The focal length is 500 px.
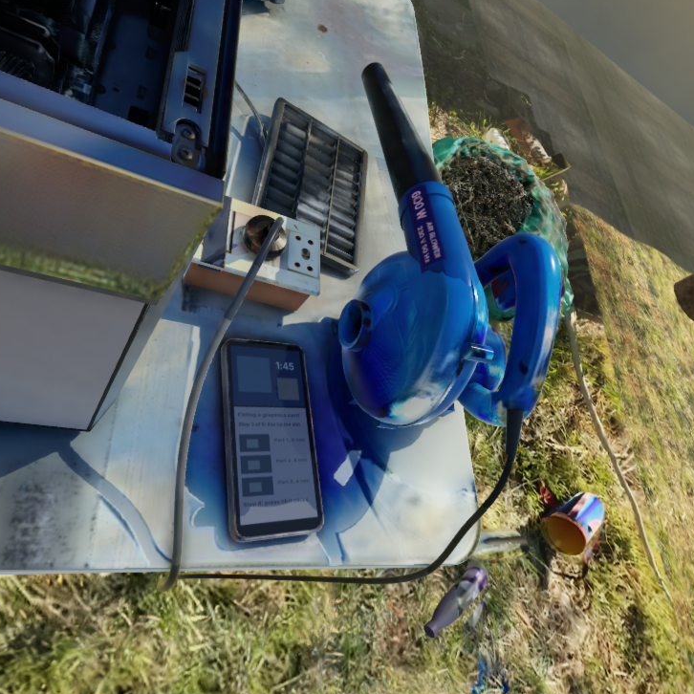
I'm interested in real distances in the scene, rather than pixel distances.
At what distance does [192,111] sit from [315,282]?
0.243 m

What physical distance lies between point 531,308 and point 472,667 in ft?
3.802

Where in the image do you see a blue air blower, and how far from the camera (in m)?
[418, 361], 0.363 m

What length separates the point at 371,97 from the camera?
0.512 meters

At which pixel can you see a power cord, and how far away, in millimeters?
[256,234], 410 millimeters

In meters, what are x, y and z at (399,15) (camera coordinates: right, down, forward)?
(0.082, -0.520, 0.781)

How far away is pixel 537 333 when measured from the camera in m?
0.387

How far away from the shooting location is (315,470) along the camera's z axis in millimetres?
408

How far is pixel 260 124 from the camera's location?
532 millimetres

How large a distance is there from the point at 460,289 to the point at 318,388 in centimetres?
16.4

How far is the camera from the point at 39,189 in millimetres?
158

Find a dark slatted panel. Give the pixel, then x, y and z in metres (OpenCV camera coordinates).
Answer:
[292,169], at (-0.058, -0.189, 0.532)

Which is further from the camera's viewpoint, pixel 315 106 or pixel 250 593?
pixel 250 593

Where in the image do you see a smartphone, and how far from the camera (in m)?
(292, 494), 0.389 m

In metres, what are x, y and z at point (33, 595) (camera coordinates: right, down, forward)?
(-0.529, 0.419, 0.850)

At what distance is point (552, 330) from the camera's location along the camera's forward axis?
390 millimetres

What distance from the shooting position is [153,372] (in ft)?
1.261

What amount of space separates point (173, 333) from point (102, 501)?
13.7 cm

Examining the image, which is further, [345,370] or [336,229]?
[336,229]

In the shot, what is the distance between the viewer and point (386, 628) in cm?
113.5

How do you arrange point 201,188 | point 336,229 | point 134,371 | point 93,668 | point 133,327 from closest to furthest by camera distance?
point 201,188 < point 133,327 < point 134,371 < point 336,229 < point 93,668
